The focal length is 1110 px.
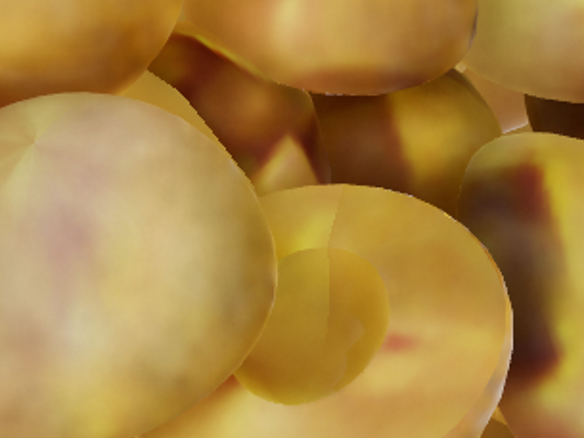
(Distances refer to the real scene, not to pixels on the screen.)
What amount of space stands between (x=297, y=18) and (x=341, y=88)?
16 mm

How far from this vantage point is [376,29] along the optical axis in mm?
195

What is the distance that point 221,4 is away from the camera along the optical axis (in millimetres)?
200

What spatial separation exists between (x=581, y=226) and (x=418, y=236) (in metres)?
0.032

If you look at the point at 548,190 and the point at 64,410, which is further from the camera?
the point at 548,190

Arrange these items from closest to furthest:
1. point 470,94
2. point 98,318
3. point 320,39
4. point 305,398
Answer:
point 98,318 → point 305,398 → point 320,39 → point 470,94

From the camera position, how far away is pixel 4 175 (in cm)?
15.3

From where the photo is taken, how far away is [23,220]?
0.489 ft

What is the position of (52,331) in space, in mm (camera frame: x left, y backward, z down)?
(32, -146, 15)

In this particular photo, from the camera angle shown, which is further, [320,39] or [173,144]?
[320,39]

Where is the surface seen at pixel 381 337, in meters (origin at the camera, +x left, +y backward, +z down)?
(-0.014, -0.171, 0.018)

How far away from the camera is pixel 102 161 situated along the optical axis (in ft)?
0.508

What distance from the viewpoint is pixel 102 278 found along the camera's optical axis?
148mm

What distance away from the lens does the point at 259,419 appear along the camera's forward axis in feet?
0.515

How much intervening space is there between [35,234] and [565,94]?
0.389 feet

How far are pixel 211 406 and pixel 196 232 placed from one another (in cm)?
2.6

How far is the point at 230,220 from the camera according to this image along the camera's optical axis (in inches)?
6.37
